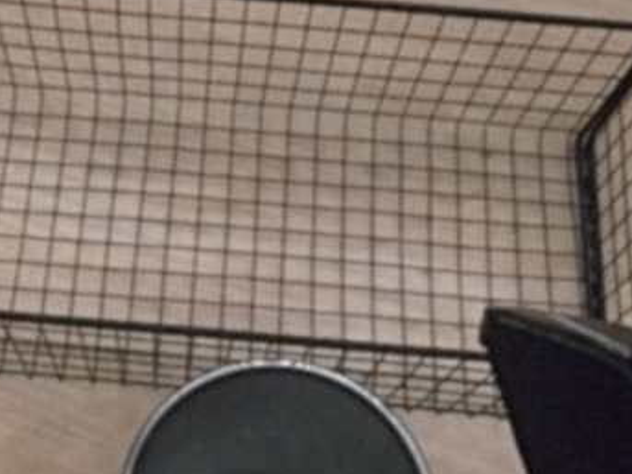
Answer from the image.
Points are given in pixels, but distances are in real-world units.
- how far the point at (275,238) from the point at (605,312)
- Somewhere around 14.3 cm.
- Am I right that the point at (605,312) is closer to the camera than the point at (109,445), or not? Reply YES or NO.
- NO
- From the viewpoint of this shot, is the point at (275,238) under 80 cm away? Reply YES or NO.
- YES
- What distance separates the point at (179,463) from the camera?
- 26.3 cm or so.
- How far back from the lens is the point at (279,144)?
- About 40.0 cm.
